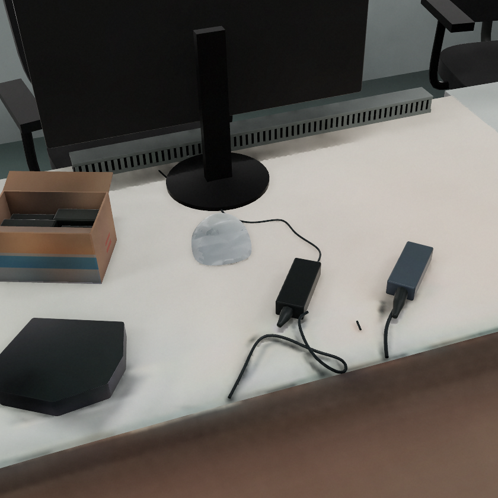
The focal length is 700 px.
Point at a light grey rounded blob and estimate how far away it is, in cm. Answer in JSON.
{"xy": [213, 240], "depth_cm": 120.0}
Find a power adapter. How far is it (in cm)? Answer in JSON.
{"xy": [409, 258], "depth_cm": 111.8}
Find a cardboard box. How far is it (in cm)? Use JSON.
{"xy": [33, 207], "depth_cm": 119.1}
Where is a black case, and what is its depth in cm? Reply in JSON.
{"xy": [67, 364], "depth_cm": 95.9}
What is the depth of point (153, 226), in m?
1.256
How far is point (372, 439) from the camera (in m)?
0.869
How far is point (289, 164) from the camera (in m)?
1.405
